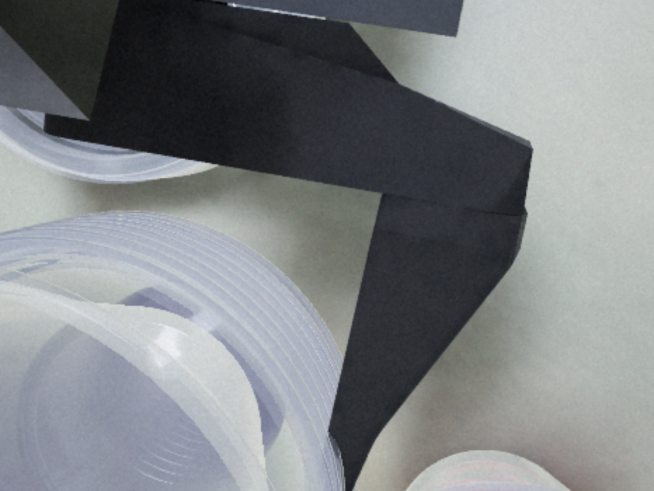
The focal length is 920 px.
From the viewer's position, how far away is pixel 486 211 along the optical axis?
126mm

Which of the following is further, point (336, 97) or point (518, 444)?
point (518, 444)

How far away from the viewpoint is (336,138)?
0.129 m

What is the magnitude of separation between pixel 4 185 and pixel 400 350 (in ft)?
0.604

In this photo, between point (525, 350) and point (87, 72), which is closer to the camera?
point (87, 72)

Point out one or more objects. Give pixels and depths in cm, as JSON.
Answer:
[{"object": "clear plastic lid", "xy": [68, 164], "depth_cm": 23.0}]

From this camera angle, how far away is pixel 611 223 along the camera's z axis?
0.859ft

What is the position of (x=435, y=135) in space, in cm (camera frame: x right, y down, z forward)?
(1.5, -1.5, 12.8)

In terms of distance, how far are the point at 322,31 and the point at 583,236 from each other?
0.158 m

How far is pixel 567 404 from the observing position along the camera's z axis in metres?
0.268

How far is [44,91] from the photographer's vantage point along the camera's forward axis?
0.240ft

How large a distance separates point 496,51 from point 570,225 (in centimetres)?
5.2

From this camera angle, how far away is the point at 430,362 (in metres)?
0.140

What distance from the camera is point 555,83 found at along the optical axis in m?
0.260

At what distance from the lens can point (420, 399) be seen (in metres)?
0.273

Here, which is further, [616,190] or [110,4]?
[616,190]

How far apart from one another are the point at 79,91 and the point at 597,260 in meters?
0.211

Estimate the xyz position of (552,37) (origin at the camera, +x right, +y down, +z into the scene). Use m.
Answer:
(0.061, -0.056, 0.259)
